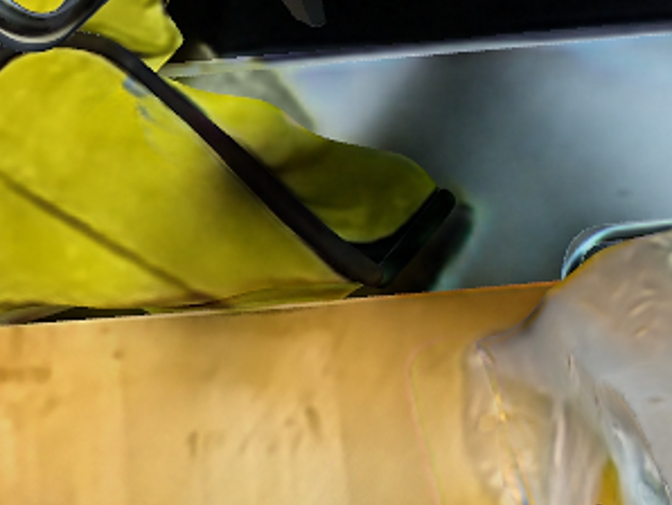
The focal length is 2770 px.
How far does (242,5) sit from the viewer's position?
0.97 meters

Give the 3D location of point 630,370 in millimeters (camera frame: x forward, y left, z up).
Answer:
(804, -85, -34)

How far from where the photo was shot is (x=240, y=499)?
85.3cm

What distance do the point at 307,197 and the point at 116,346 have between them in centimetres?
7.8

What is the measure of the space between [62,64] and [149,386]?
0.358 feet

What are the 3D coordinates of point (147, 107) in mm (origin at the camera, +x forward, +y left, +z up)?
(886, 60, 46)

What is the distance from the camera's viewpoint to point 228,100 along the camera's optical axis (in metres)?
0.90

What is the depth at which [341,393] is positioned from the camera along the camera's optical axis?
872 mm

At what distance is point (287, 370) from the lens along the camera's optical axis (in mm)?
876

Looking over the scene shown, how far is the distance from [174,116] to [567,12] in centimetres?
16.2

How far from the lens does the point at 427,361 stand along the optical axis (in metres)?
0.88

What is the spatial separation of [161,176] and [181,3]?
0.371ft

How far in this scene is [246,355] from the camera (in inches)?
34.61

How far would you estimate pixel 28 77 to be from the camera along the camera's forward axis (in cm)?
89.2

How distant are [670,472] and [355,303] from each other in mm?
167

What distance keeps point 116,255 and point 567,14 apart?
0.19 metres

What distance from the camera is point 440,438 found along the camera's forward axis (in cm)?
86.3

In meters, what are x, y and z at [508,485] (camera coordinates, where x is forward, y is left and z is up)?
(0.853, -0.053, -0.072)
